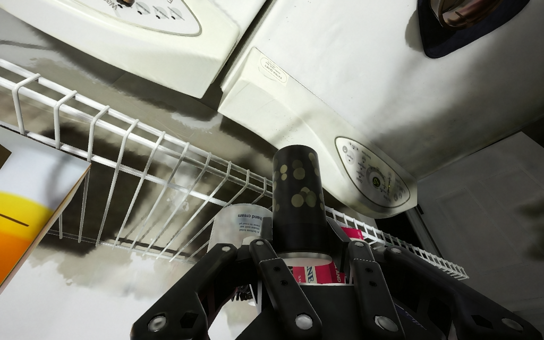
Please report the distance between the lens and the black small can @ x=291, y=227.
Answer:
14.2 cm
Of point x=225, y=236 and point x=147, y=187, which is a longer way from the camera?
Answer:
Point x=147, y=187
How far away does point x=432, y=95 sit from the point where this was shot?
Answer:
49.6 cm
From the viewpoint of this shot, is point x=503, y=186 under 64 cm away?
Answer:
No
